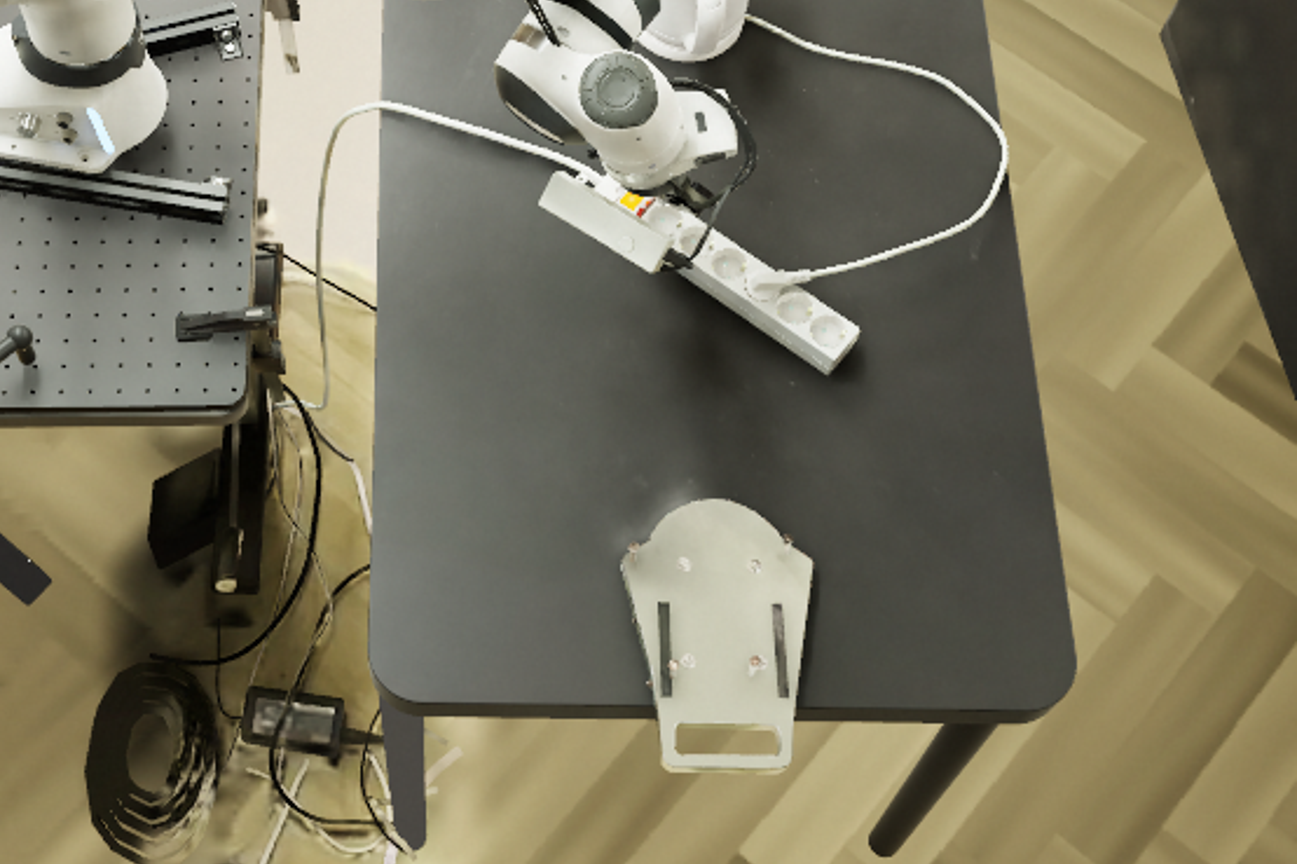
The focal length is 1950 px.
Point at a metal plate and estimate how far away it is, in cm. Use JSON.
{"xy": [736, 645], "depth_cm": 190.5}
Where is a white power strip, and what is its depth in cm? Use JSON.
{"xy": [820, 331], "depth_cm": 205.0}
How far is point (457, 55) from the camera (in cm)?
224.0
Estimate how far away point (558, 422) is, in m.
2.035
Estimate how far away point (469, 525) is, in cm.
198.6
